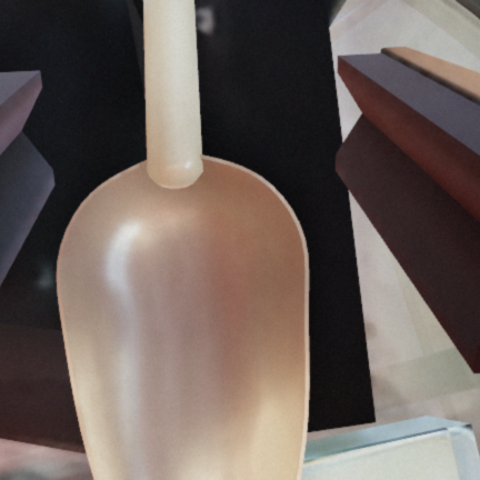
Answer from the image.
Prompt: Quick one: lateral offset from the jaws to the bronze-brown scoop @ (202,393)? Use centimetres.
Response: right: 0.3

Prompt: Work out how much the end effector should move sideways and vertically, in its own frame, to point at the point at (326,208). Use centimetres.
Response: right: 4.0, down: 4.3

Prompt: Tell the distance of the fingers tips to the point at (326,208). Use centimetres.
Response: 9.4

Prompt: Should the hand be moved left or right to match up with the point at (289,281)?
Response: right

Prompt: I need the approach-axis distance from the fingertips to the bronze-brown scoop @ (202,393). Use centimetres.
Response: 4.3

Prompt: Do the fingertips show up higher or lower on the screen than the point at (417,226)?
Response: higher

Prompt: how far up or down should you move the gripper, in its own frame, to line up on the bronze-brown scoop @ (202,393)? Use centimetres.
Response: down: 8.6

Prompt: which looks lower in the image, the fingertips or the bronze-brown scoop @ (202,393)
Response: the bronze-brown scoop @ (202,393)

